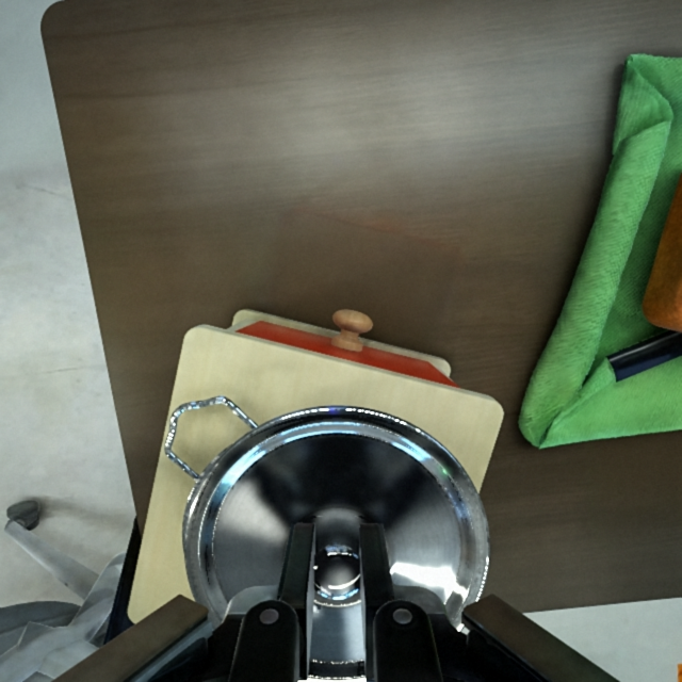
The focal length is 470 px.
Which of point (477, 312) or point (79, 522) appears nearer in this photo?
point (477, 312)

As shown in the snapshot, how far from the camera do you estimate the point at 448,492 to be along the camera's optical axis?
0.150 metres

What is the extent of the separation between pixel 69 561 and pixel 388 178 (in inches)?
42.89

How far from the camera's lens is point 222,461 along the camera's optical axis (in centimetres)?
14.6

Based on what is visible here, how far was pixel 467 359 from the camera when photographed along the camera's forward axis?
0.320 m

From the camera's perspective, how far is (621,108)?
0.930 ft

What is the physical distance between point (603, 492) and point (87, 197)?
0.405m

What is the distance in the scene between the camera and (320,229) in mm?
306

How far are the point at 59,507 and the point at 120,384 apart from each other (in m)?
1.007

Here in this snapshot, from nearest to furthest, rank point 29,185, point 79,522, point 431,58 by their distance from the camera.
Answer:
1. point 431,58
2. point 29,185
3. point 79,522

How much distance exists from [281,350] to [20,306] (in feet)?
3.525

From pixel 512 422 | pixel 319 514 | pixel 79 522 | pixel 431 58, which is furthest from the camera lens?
pixel 79 522

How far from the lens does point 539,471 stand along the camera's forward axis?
0.332m

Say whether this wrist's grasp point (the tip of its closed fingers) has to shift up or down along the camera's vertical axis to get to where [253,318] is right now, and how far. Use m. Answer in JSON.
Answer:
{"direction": "up", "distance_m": 0.081}

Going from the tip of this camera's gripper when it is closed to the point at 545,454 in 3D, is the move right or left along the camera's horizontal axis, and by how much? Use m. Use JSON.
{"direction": "right", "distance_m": 0.145}

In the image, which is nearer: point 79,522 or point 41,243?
point 41,243

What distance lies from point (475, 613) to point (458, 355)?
0.765 feet

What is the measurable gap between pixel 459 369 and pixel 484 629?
0.237m

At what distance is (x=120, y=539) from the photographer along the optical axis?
3.675ft

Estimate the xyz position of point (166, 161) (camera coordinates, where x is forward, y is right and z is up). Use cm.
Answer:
(30.0, -11.1, 11.5)

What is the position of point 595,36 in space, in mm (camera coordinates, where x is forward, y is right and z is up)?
(287, 155, 186)

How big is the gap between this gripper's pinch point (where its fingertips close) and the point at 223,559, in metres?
0.038

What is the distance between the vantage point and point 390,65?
11.41 inches

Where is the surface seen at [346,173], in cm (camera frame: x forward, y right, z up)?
(30.0, 0.4, 10.7)

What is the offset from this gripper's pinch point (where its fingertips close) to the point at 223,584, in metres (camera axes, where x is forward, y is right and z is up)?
(0.007, -0.037, -0.014)

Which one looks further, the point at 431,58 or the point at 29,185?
the point at 29,185

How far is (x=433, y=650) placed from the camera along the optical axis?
9.3 centimetres
